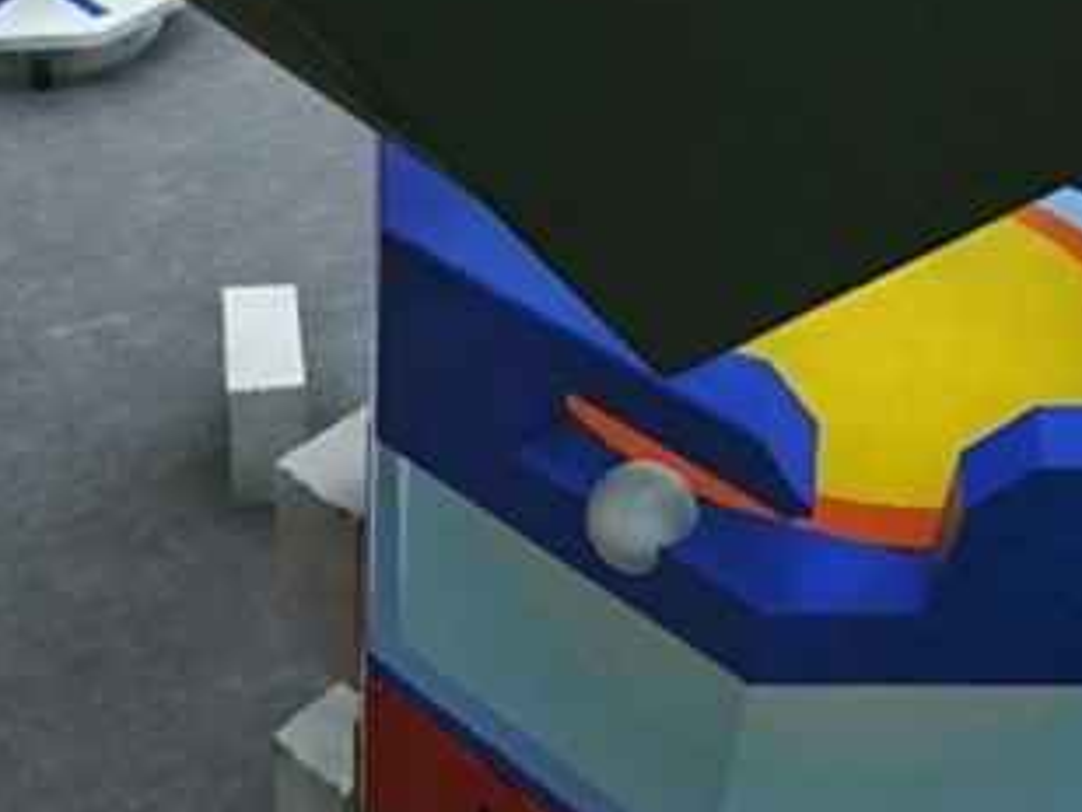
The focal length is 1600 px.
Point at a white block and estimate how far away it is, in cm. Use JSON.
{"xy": [264, 365], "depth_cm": 27.2}
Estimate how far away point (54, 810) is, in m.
0.23
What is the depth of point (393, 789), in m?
0.13
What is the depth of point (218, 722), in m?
0.24
